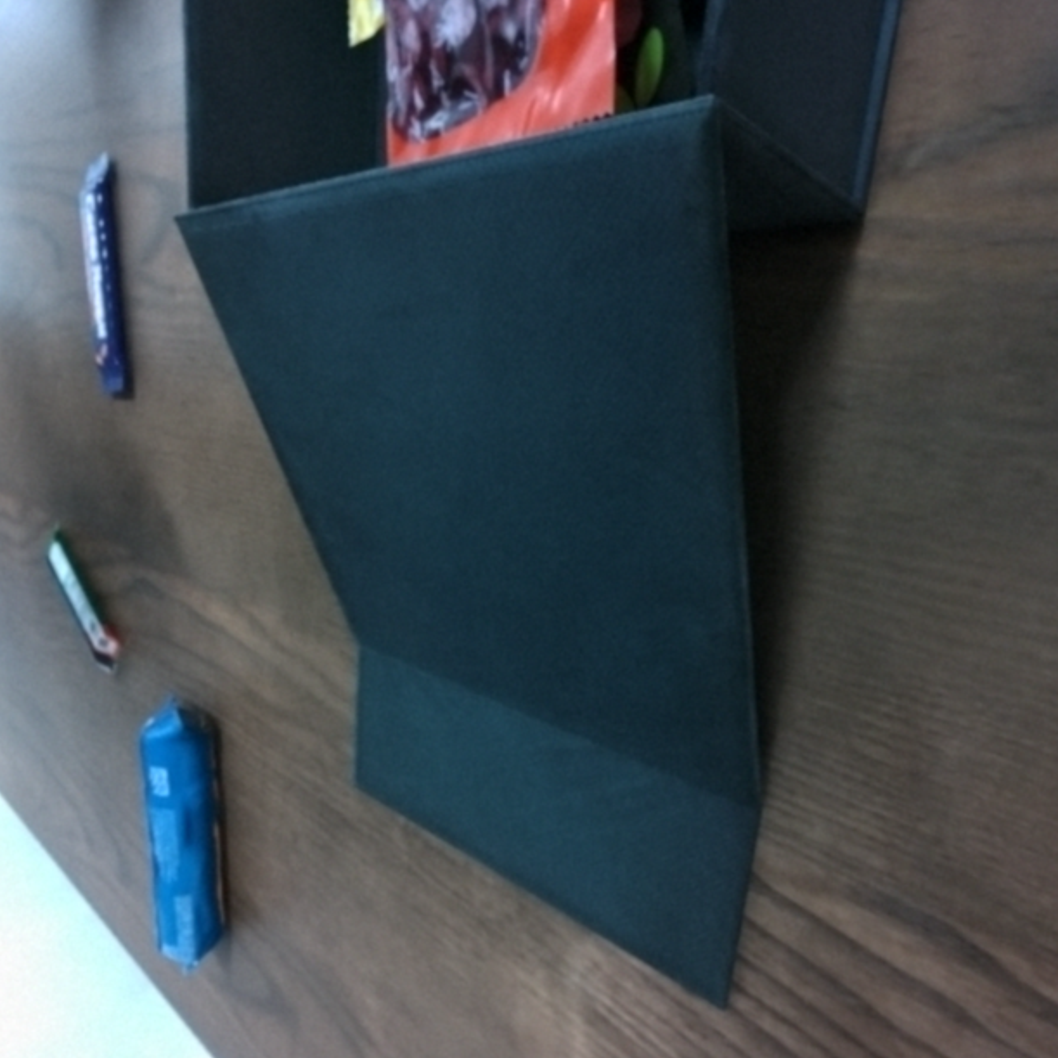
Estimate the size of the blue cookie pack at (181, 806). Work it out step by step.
Real size ≈ 17.2 cm
Opposite edges: (172, 694), (195, 964)
Size in pixels = sqrt((195 - 172)^2 + (964 - 694)^2) = 271 px
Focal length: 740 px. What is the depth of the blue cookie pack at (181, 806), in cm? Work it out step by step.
Distance from the camera = focal length * real size / size in pixels = 740 * 17.2 / 271 = 47.0 cm
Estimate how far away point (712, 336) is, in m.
0.149
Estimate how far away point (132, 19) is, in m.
0.409
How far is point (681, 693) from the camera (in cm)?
21.7
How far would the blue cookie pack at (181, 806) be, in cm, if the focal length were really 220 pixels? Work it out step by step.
Distance from the camera = focal length * real size / size in pixels = 220 * 17.2 / 271 = 14.0 cm
